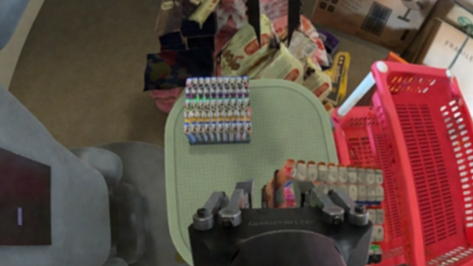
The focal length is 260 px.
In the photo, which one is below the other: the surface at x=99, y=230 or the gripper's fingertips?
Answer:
the surface at x=99, y=230
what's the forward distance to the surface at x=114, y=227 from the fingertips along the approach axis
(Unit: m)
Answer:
0.158 metres
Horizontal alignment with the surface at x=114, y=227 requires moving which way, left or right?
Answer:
left
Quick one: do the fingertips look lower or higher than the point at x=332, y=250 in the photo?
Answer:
higher
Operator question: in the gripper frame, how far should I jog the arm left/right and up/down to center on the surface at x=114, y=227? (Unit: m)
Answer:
0.291 metres to the left and 0.146 metres down
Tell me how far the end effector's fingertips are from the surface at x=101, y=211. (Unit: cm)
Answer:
27.5 centimetres
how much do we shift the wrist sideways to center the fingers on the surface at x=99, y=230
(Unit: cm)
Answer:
24.6 centimetres to the left
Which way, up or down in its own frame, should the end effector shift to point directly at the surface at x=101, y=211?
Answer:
down
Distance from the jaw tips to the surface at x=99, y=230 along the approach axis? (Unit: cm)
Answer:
5.6 centimetres
